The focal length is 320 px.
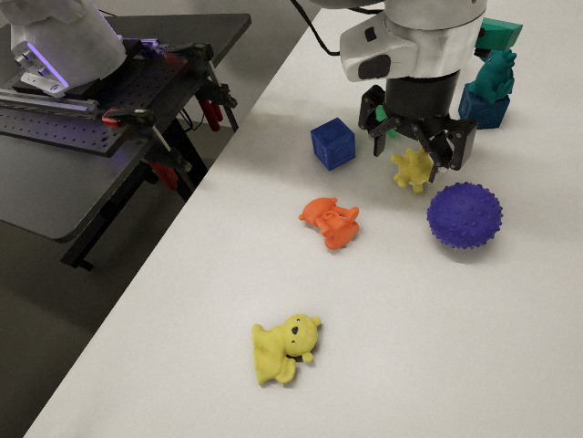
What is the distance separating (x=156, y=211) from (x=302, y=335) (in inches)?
49.79

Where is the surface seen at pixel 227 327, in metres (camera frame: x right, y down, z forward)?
(-0.087, 0.146, 0.433)

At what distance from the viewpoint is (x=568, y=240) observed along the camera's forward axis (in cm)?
40.9

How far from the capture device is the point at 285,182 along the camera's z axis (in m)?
0.56

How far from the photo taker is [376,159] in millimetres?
545

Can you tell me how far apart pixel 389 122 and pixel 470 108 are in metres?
0.19

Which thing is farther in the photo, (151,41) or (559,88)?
(151,41)

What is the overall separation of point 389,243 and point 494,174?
0.646ft

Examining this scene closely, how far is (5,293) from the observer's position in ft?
4.47

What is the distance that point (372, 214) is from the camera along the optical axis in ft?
1.60

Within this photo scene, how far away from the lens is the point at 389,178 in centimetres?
51.8

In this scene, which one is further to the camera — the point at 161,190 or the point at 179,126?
the point at 161,190

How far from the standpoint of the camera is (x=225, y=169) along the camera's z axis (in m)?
0.60

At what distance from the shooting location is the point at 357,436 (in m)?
0.34

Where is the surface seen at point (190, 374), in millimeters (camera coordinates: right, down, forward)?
(-128, 198, 408)

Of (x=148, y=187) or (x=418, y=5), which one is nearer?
(x=418, y=5)

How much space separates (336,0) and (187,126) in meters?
1.64
